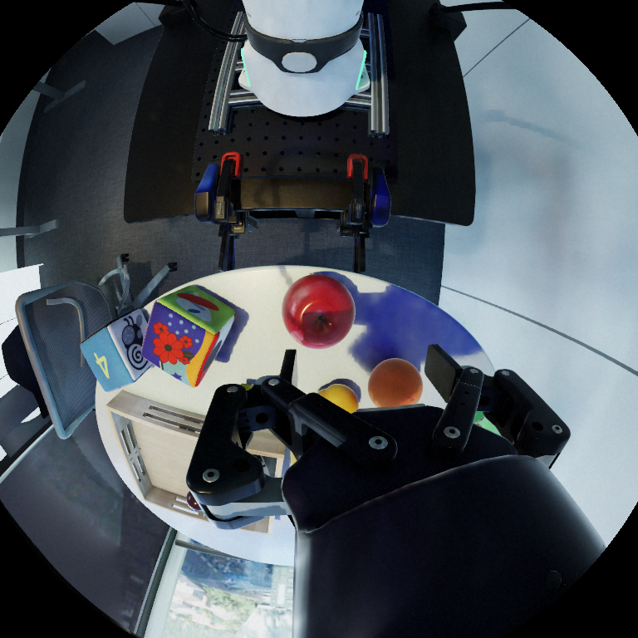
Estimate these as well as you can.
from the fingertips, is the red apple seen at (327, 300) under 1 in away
Nope
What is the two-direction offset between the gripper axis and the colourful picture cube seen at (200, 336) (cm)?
Left by 14.2 cm, down by 1.2 cm
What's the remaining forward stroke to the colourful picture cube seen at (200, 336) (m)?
0.058 m
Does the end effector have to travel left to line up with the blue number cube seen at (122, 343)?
Yep
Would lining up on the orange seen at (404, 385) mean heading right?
Yep
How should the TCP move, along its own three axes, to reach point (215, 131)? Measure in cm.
Left by 17.4 cm, up by 24.6 cm, forward by 19.0 cm
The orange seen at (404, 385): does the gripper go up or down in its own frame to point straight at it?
Down
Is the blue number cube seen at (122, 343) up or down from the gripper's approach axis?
Down
